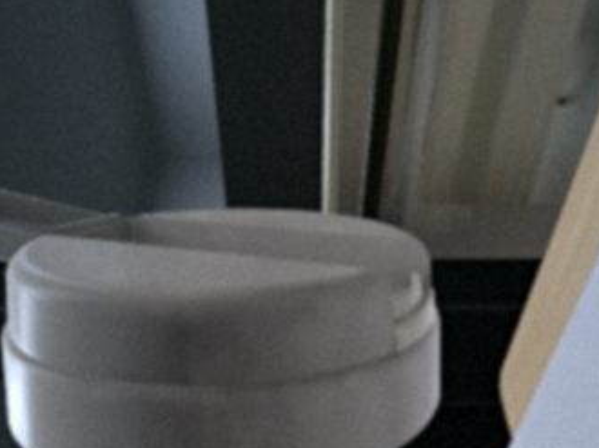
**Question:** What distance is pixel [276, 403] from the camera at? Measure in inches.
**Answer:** 3.3 inches

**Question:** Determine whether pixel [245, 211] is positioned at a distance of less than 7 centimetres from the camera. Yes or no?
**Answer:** no

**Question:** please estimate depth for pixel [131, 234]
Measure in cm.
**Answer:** 14.5 centimetres

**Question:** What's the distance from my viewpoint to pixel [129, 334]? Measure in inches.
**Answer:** 3.3 inches

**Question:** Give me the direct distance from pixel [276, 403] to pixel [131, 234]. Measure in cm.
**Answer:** 7.5 centimetres

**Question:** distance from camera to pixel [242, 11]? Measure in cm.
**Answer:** 140.8 centimetres

